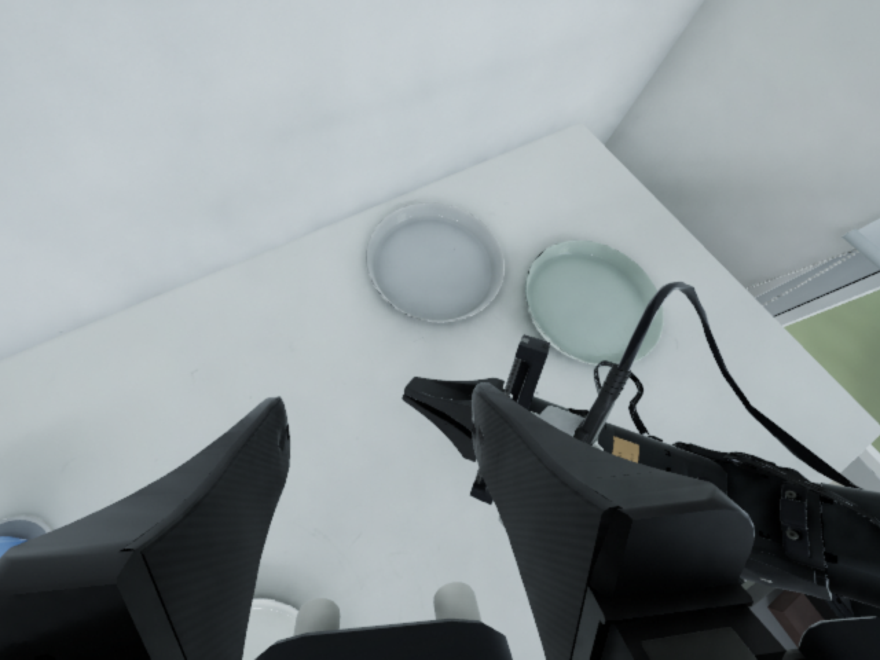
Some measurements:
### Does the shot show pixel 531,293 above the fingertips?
yep

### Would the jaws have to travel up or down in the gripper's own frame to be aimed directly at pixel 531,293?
down

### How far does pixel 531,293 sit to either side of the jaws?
right: 21.2 cm

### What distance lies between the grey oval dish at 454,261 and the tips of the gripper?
about 42.3 cm

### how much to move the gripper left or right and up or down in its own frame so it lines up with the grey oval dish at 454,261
right: 11.1 cm / down: 3.3 cm

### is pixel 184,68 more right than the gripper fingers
nope

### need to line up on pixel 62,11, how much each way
left: 18.5 cm / up: 16.7 cm

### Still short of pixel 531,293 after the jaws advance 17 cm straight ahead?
yep

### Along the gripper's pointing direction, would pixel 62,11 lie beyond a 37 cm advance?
nope

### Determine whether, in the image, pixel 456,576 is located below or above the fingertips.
below

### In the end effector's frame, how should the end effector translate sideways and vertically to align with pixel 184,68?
left: 14.0 cm / up: 15.1 cm

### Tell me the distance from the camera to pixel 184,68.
about 28.7 cm

